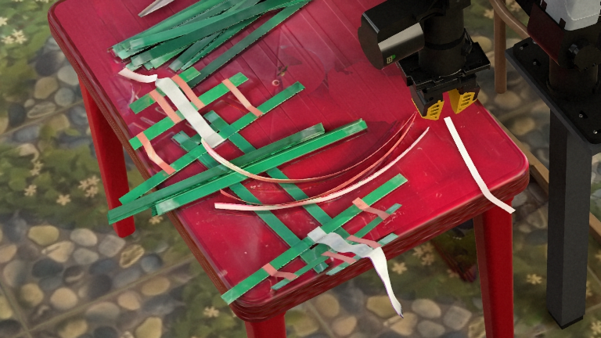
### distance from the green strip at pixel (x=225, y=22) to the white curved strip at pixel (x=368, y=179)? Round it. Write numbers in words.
thirty-five centimetres

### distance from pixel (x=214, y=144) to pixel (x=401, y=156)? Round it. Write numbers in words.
twenty-five centimetres

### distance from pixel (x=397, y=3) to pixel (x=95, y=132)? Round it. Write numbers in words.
seventy-nine centimetres

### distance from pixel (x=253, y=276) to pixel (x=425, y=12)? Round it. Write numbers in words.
forty-one centimetres

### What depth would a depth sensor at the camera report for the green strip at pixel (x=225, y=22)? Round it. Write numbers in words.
two hundred eighty centimetres

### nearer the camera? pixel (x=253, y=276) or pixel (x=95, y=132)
pixel (x=253, y=276)

